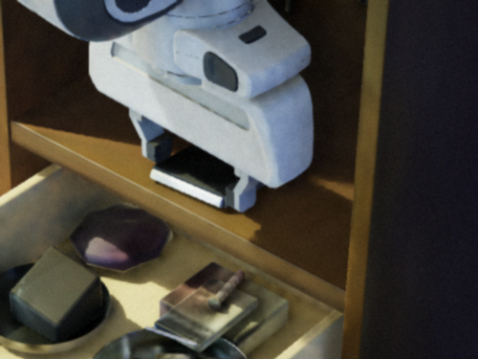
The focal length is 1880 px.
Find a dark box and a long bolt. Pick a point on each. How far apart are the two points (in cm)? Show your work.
Dark box: pixel (59, 296), depth ~ 147.0 cm
Long bolt: pixel (216, 300), depth ~ 145.8 cm
Difference across the image ~ 12.3 cm
Depth difference = 147.0 - 145.8 = 1.2 cm
Straight-line distance = sqrt(difference across the image**2 + depth difference**2) = sqrt(12.3**2 + 1.2**2) = 12.4 cm
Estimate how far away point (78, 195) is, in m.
1.571
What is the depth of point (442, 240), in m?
1.407
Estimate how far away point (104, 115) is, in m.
1.514
